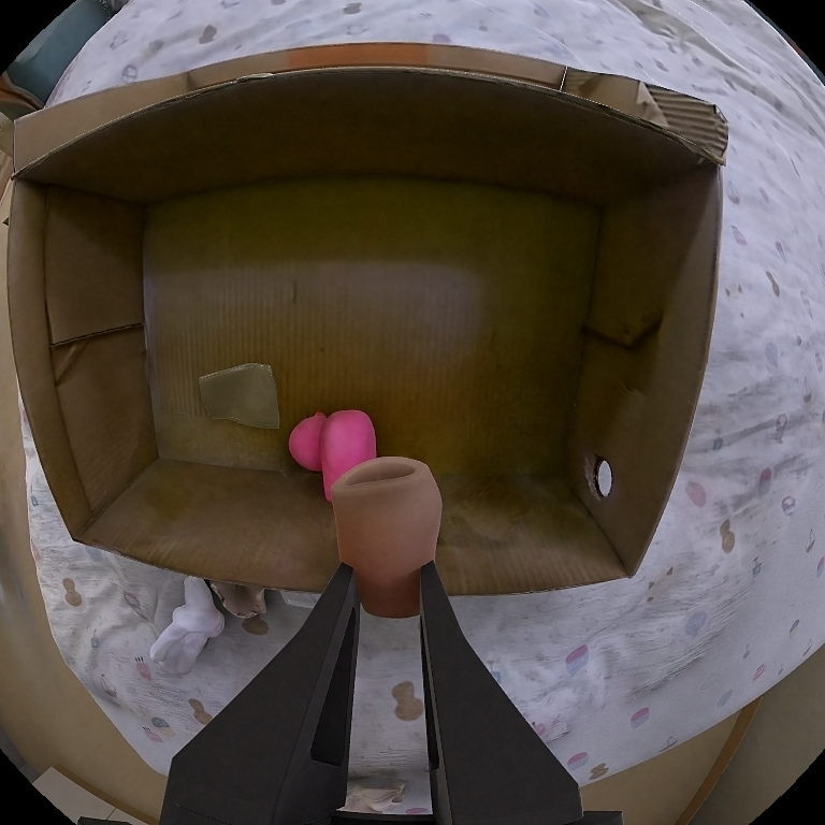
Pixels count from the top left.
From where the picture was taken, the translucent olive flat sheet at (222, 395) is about 18.9 centimeters away.
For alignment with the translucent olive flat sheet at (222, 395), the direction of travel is left.
